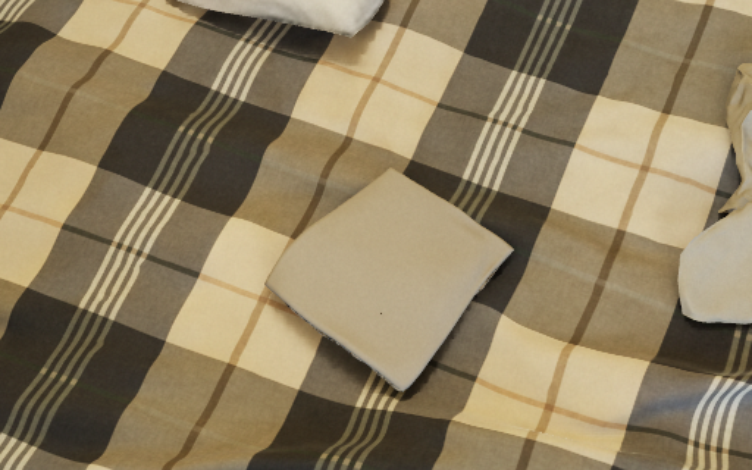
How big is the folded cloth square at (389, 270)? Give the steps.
Real span ≈ 17.5 cm
Edge pixels: (321, 218), (457, 321)
Span in pixels = √((457 − 321)² + (321 − 218)²) = 171 px
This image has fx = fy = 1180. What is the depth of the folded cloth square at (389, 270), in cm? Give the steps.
Distance from the camera = focal length × real span / span in pixels = 1180 × 17.5 / 171 = 120.8 cm
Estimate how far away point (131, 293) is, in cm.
121.4
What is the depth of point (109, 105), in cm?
131.4
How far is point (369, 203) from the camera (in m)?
1.235
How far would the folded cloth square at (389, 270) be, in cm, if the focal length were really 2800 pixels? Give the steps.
Distance from the camera = focal length × real span / span in pixels = 2800 × 17.5 / 171 = 286.5 cm
